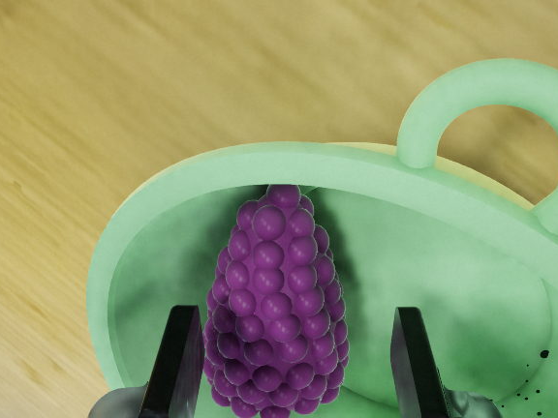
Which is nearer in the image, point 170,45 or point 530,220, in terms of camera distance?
point 530,220

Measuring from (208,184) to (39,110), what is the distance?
0.428ft

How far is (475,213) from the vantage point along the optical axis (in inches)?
3.26

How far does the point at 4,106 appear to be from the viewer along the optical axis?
0.21 meters

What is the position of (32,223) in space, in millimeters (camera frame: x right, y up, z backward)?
(-114, -7, -244)

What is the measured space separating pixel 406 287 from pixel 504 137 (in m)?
0.06

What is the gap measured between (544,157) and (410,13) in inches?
1.98

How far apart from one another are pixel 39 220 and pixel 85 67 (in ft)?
0.29

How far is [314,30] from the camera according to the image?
140 millimetres

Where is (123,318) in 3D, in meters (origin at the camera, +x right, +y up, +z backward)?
(-0.046, -0.033, -0.156)

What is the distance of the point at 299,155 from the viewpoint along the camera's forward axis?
93 millimetres

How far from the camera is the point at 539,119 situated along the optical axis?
0.12 metres

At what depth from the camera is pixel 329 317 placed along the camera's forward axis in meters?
0.16

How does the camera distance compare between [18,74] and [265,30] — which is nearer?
[265,30]

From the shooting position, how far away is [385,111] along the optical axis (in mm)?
142

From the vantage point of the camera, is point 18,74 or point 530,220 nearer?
point 530,220

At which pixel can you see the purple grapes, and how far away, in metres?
(269,273), 0.146 metres

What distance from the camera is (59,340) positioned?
28.7 cm
